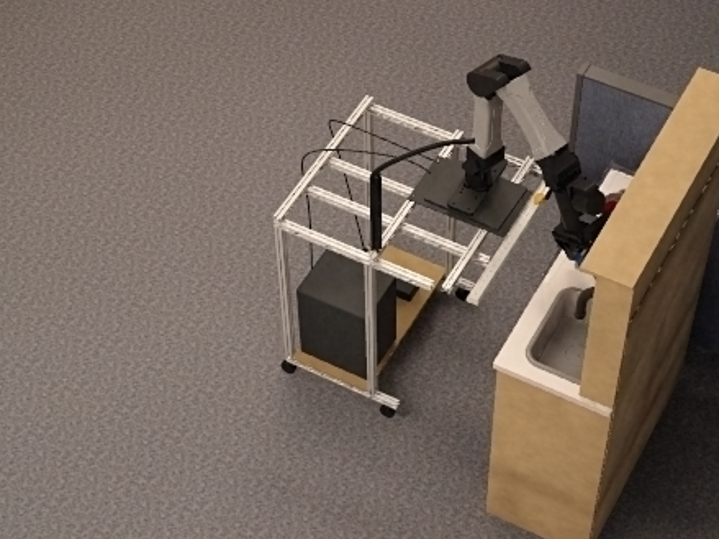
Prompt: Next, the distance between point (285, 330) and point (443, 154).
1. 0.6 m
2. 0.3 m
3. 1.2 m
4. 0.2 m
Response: 1.

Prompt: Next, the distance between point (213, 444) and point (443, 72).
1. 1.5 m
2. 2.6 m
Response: 1.

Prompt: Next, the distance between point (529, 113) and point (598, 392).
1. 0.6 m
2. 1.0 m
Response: 1.

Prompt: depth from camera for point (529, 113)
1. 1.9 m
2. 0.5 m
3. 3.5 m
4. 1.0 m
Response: 3.

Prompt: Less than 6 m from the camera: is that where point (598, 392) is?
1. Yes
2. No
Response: 1.

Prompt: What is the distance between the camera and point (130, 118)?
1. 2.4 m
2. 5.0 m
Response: 2.

